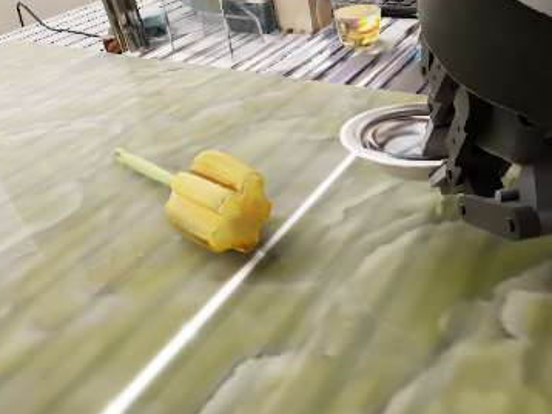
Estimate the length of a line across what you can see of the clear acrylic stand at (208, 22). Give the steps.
Physical span ≈ 12.2 cm
Edge pixels: (165, 20), (260, 26)
Apparent span = √((260 − 165)² + (26 − 20)²) = 95 px
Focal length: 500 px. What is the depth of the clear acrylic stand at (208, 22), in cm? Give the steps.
Distance from the camera = focal length × physical span ÷ apparent span = 500 × 12.2 ÷ 95 = 64.2 cm
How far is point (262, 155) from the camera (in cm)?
42.5
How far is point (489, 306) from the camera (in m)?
0.269
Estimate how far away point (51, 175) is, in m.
0.434
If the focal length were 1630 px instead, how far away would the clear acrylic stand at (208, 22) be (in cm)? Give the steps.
Distance from the camera = focal length × physical span ÷ apparent span = 1630 × 12.2 ÷ 95 = 209.3 cm
